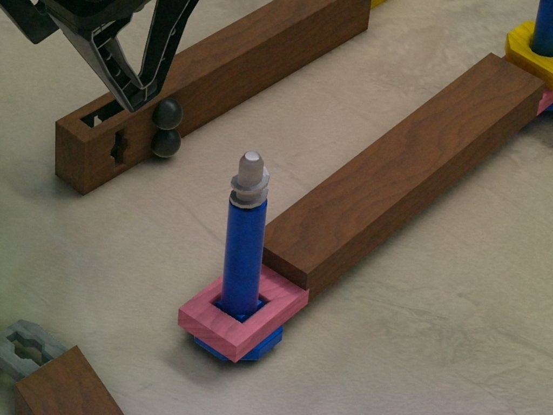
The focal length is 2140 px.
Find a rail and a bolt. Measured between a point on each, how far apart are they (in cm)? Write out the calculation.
Rail: at (323, 232), depth ≈ 74.3 cm
Bolt: at (234, 298), depth ≈ 71.7 cm
Gap across the image ≈ 3.8 cm
Depth gap = 74.3 − 71.7 = 2.6 cm
Total distance = √(gap across the image² + depth gap²) = √(3.8² + 2.6²) = 4.6 cm
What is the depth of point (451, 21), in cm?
87.7
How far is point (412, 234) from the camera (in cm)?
78.1
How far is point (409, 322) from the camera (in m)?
0.748
